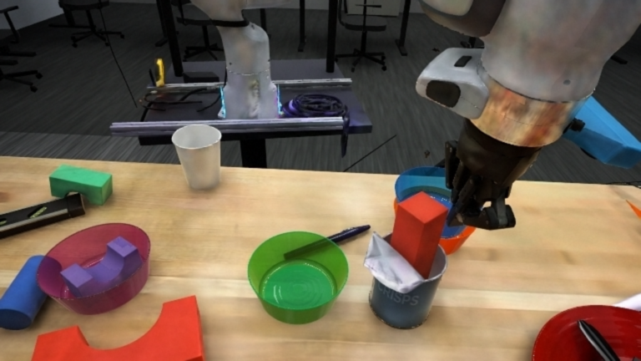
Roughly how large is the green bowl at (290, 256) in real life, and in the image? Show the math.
Real size ≈ 11.9 cm
Edges: (278, 234), (322, 316)
Size in pixels = √((322 - 278)² + (316 - 234)²) = 93 px
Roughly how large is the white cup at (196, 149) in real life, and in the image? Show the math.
Real size ≈ 11.1 cm
Edges: (196, 124), (196, 189)
Size in pixels = 189 - 124 = 65 px
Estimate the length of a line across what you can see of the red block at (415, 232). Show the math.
Real size ≈ 7.3 cm
Edges: (407, 261), (427, 194)
Size in pixels = √((427 - 407)² + (261 - 194)²) = 70 px
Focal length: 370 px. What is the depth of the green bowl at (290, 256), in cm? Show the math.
Distance from the camera = focal length × real size / size in pixels = 370 × 11.9 / 93 = 47.3 cm
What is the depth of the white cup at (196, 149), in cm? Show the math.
Distance from the camera = focal length × real size / size in pixels = 370 × 11.1 / 65 = 63.2 cm
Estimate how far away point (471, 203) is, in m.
0.412
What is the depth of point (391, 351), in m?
0.405
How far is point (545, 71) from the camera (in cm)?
26.0
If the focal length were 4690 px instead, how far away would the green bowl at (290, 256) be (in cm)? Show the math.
Distance from the camera = focal length × real size / size in pixels = 4690 × 11.9 / 93 = 600.1 cm
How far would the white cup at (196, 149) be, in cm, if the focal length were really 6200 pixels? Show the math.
Distance from the camera = focal length × real size / size in pixels = 6200 × 11.1 / 65 = 1058.8 cm
